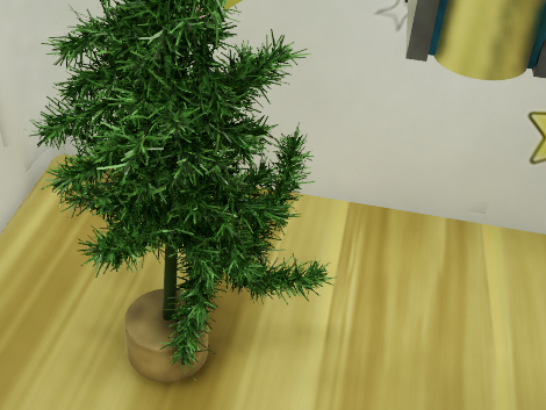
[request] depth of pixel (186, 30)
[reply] The depth of pixel (186, 30) is 0.466 m.
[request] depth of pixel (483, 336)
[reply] The depth of pixel (483, 336) is 0.714 m.
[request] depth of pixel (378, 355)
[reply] The depth of pixel (378, 355) is 0.686 m.
